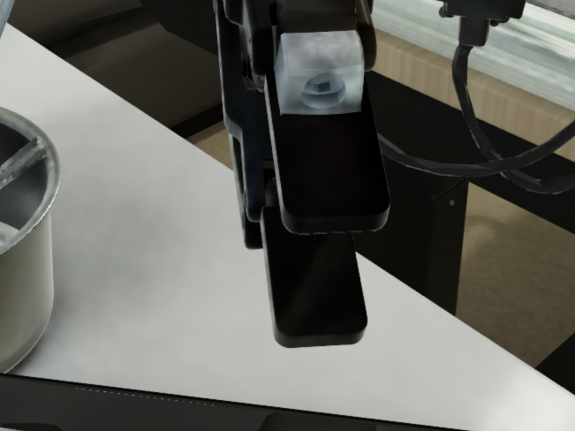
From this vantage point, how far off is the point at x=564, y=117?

The depth of the point at x=564, y=117 is 0.753 metres.

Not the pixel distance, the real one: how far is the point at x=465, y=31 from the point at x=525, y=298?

The real-world distance between the point at x=465, y=31 and the point at x=525, y=298 is approximately 1.355 metres.

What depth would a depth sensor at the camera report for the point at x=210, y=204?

The distance between the lens and the point at x=210, y=204 is 0.668 metres.

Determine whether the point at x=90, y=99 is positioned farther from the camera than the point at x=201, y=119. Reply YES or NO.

NO

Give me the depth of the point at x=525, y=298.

The depth of the point at x=525, y=298 is 1.737 metres.

